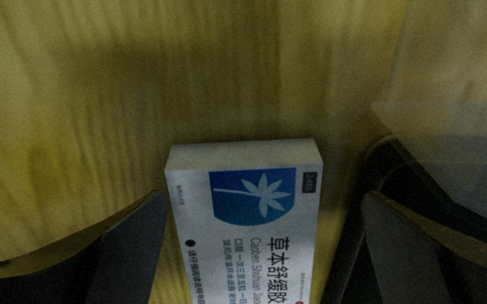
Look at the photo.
how much do we shift the wrist sideways to center the fingers on point column 73, row 194
Roughly is fine. Write numbers in words.

Eleven centimetres left.

sideways offset point column 75, row 59 vs gripper
Roughly is fine. Write numbers in words.

Eight centimetres left.

Work out how far left or right point column 84, row 16 is from the claw. Roughly is fine. Write numbers in words.

Eight centimetres left.

By how much should the gripper move forward to bring its tips level with point column 75, row 59? Roughly is fine. Write numbers in words.

Five centimetres.

